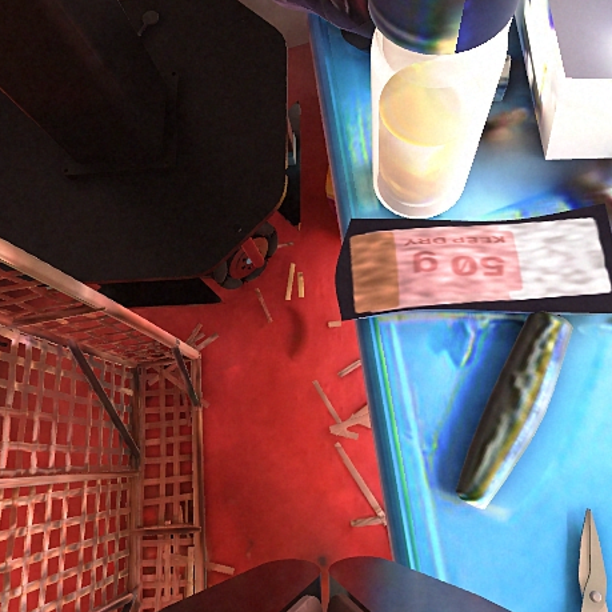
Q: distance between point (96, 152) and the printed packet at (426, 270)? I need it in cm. 58.2 centimetres
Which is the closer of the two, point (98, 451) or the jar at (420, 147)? the jar at (420, 147)
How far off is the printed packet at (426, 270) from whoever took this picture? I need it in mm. 324 millimetres
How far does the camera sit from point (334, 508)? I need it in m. 0.759 metres
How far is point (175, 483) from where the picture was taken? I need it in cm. 81.0 centimetres
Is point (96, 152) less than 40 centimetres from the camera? no
